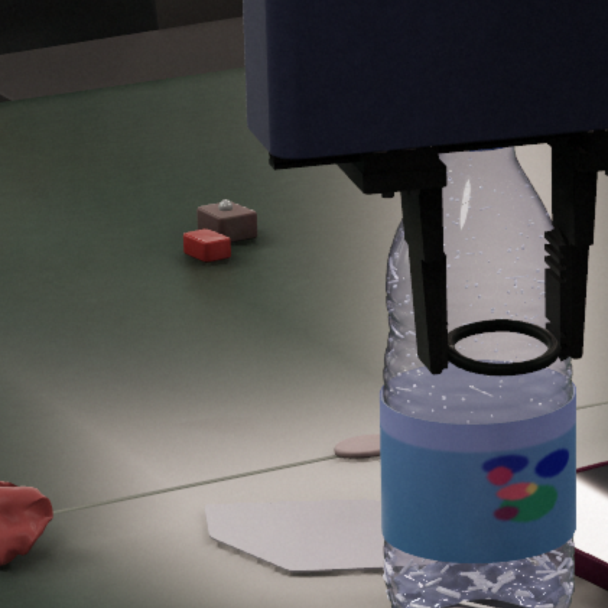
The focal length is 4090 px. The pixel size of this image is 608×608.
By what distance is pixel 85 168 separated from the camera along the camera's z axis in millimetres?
2067

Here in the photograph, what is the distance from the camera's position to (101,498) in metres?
1.61

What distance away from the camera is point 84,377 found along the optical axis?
5.753 feet

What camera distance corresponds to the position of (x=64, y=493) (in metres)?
1.62

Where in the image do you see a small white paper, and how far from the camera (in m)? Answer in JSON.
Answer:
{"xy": [285, 543], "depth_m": 1.551}

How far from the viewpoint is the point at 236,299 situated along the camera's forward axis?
6.072 feet

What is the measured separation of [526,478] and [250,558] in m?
0.15

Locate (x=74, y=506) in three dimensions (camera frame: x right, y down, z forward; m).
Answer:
(-0.090, 0.079, 1.604)

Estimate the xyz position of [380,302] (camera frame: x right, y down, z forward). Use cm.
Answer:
(3.4, -0.1, 183.9)

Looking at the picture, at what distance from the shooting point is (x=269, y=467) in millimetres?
1639

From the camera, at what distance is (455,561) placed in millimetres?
1439

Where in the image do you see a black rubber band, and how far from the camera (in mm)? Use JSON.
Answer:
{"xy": [458, 360], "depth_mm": 1267}

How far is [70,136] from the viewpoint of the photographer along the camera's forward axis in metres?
2.12
